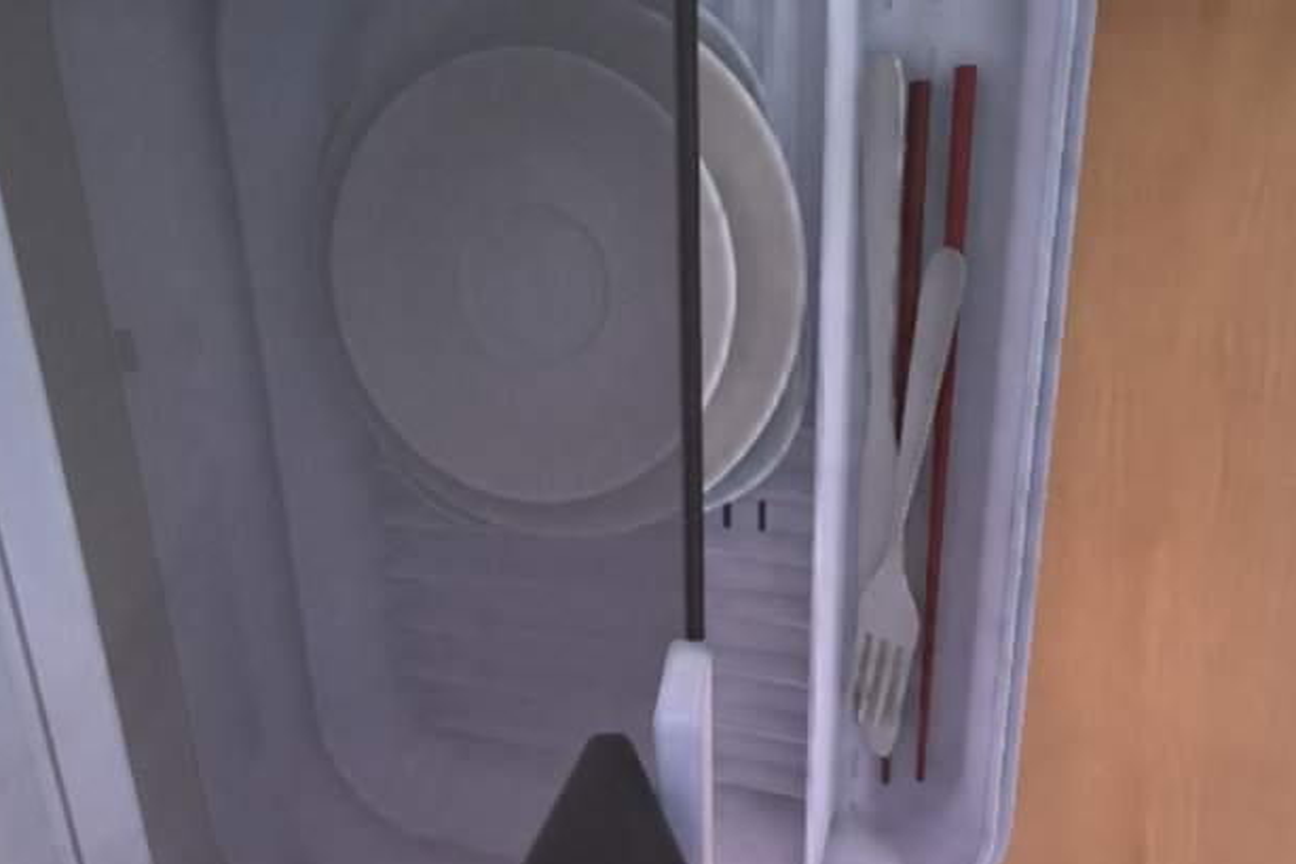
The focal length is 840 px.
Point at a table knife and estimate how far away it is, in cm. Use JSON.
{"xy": [878, 174], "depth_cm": 26.6}
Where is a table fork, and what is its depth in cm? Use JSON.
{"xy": [889, 596], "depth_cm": 29.7}
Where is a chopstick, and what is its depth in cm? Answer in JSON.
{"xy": [946, 410], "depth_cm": 27.8}
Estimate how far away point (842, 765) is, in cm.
33.4
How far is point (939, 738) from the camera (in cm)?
31.7
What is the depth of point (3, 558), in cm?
9.9
